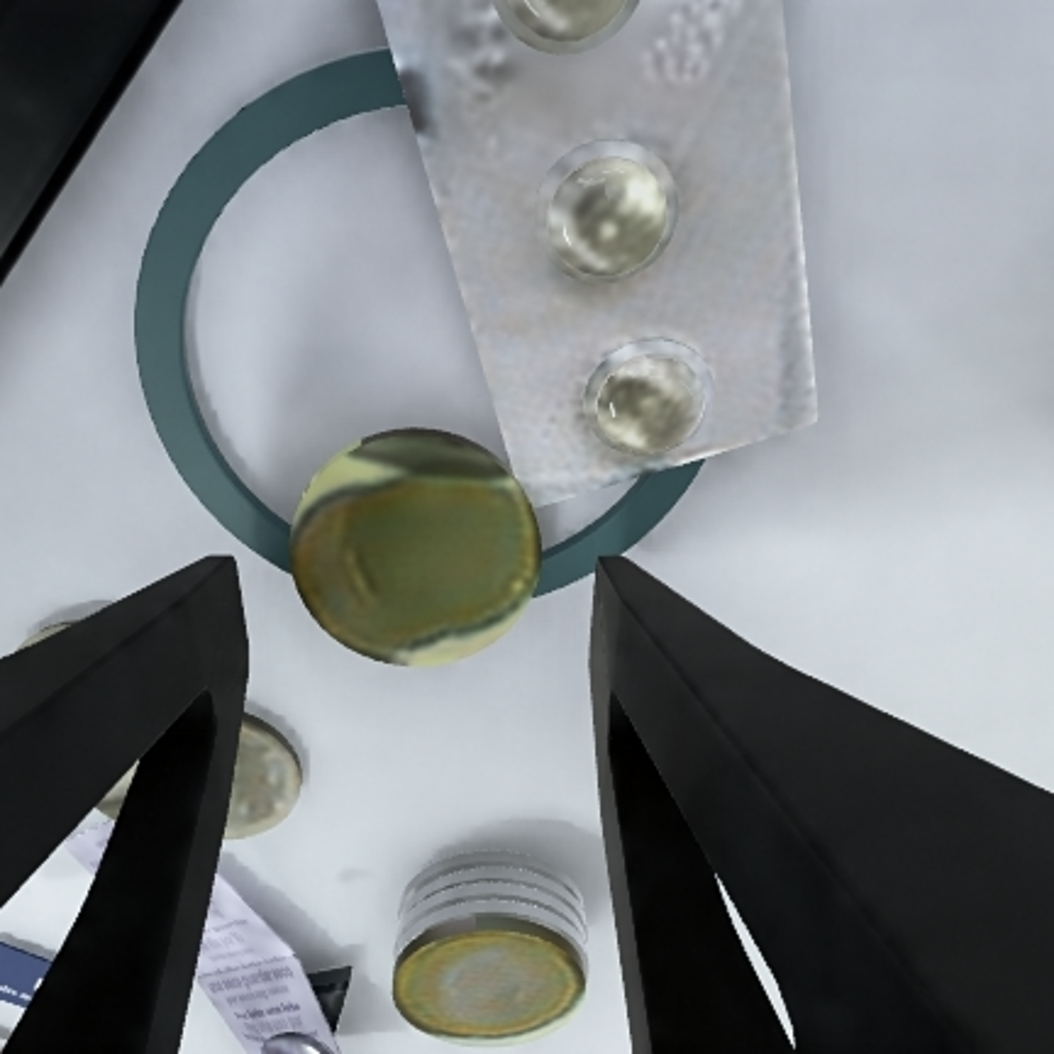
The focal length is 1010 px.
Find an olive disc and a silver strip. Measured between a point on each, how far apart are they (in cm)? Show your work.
Olive disc: at (403, 506), depth ≈ 10.7 cm
Silver strip: at (684, 223), depth ≈ 9.1 cm
Difference in the image plane ≈ 3.6 cm
Depth difference = 10.7 - 9.1 = 1.6 cm
Straight-line distance = sqrt(difference in the image plane^2 + depth difference^2) = sqrt(3.6^2 + 1.6^2) = 3.9 cm
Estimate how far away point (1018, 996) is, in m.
0.034
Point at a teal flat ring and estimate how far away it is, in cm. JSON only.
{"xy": [193, 193], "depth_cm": 9.1}
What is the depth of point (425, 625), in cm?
11.2
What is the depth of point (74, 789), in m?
0.065
